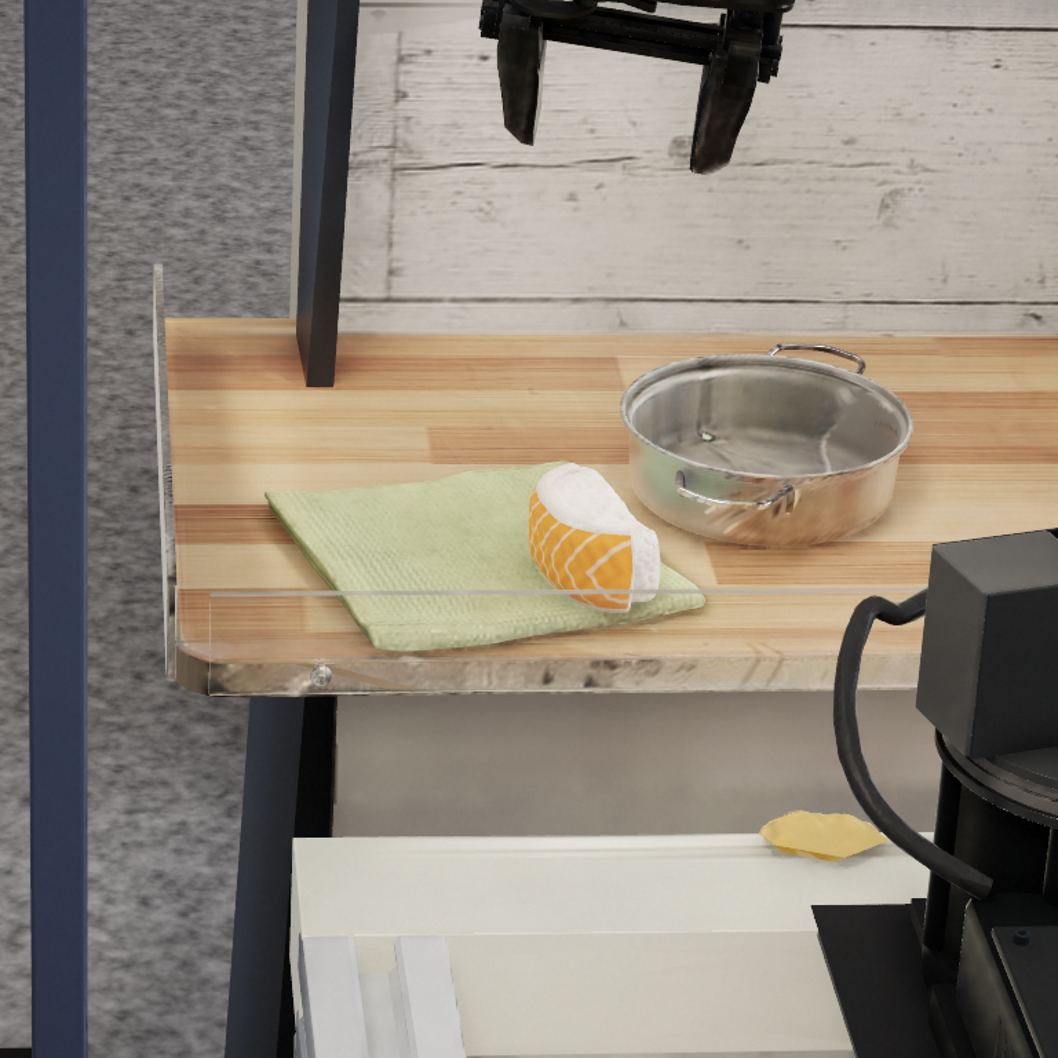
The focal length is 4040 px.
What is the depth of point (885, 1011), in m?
1.074
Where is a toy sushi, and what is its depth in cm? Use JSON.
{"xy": [595, 528], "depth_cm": 124.8}
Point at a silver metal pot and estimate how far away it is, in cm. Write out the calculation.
Pixel: (770, 456)
Endpoints: (629, 468), (913, 426)
Apparent size = sqrt((913 - 629)^2 + (468 - 426)^2) = 287 px
Actual size ≈ 9.6 cm
Depth = focal length * actual size / apparent size = 4040 * 9.6 / 287 = 135.1 cm
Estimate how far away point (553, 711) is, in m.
1.278
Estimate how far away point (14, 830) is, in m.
2.166
